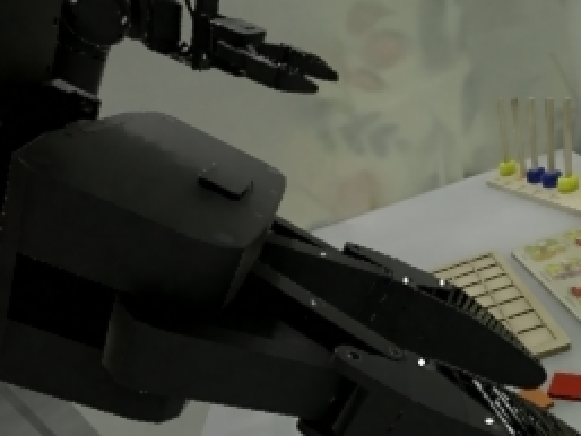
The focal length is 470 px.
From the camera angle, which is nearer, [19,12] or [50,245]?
[50,245]

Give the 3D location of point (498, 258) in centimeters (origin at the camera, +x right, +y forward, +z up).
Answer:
(25.6, 54.1, -5.0)

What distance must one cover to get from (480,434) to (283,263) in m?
0.08

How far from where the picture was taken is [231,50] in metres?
0.71

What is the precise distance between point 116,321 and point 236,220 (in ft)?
0.11

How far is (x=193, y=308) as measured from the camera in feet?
0.37

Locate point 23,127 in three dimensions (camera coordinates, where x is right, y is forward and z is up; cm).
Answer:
(-6.4, 15.3, 1.8)

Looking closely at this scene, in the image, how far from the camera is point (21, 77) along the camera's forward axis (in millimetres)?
151

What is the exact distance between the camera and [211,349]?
0.349ft

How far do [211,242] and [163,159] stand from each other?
0.04 meters

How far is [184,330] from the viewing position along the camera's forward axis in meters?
0.11

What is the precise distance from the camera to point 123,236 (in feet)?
0.35

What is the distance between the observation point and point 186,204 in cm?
12.1

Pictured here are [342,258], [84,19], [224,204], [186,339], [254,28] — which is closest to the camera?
[186,339]

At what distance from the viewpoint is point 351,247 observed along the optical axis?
0.18 meters

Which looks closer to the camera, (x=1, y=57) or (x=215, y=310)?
(x=215, y=310)

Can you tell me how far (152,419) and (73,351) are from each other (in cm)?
2.4
